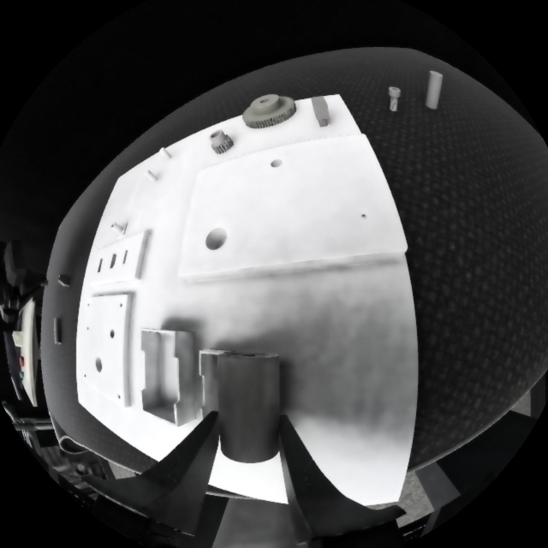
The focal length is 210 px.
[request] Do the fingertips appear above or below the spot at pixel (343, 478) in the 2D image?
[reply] Above
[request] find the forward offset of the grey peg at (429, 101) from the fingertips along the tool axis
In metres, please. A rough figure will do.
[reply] 0.10 metres
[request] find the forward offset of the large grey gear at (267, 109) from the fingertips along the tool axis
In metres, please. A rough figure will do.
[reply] 0.13 metres
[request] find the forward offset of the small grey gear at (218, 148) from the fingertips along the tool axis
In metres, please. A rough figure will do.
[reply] 0.14 metres
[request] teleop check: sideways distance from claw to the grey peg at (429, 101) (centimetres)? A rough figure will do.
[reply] 20 centimetres right
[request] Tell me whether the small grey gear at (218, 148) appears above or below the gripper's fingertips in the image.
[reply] Above
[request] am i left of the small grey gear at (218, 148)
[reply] No
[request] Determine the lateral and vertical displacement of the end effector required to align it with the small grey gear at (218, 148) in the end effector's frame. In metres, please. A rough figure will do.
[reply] 0.04 metres left, 0.18 metres up
